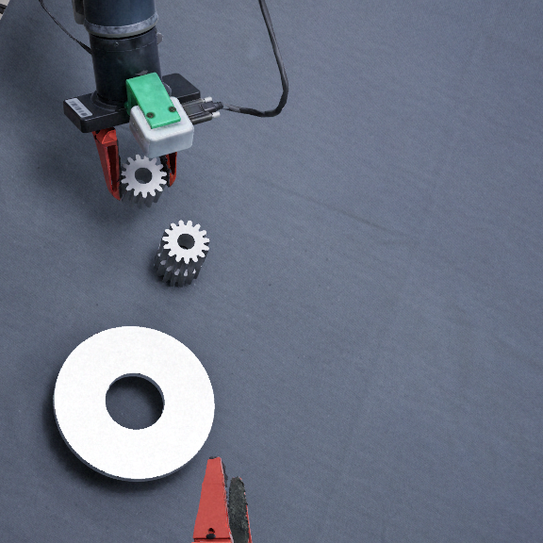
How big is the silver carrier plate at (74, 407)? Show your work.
Actual size ≈ 13.7 cm
Opposite edges: (61, 367), (206, 440)
Size in the image = √((206 - 61)² + (440 - 367)²) = 162 px
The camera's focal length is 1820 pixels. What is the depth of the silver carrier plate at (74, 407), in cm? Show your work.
Distance from the camera = focal length × actual size / size in the image = 1820 × 13.7 / 162 = 153.9 cm
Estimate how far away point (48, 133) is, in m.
1.67
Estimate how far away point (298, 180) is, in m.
1.69
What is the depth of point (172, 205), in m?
1.66
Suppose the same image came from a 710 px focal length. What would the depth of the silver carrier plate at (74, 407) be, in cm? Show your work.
Distance from the camera = focal length × actual size / size in the image = 710 × 13.7 / 162 = 60.0 cm
